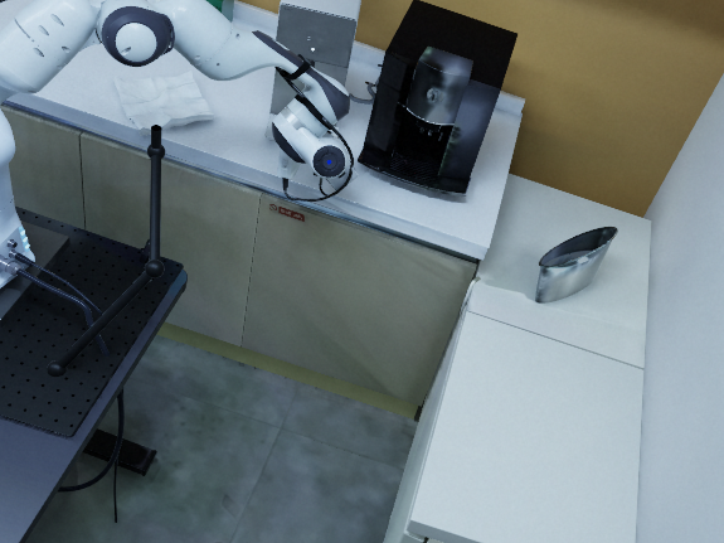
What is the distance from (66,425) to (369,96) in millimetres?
1234

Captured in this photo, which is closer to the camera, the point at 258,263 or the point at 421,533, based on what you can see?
the point at 421,533

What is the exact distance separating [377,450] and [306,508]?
0.294 meters

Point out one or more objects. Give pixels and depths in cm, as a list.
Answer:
- grey bin (583, 266): 210.2 cm
- white cloth (186, 103): 221.7 cm
- black coffee machine (440, 83): 194.8 cm

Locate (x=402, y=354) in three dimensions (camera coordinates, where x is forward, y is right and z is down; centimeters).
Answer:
(243.0, 11.7, 23.8)

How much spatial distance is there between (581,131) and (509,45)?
19.03 inches

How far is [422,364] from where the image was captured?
7.991 feet

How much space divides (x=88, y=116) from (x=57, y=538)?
1.078m

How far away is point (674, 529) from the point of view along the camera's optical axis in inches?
60.67

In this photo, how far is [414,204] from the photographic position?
6.954 ft

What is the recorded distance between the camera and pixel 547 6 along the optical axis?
2.261 metres

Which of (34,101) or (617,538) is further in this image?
(34,101)

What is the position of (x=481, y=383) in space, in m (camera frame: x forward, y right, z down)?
(1.928, 0.274, 0.257)

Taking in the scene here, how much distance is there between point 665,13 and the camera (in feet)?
7.140

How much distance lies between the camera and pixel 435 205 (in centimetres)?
213.0

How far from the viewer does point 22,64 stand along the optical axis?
1.537 meters

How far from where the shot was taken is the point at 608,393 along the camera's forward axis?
197.2cm

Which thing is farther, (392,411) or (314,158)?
(392,411)
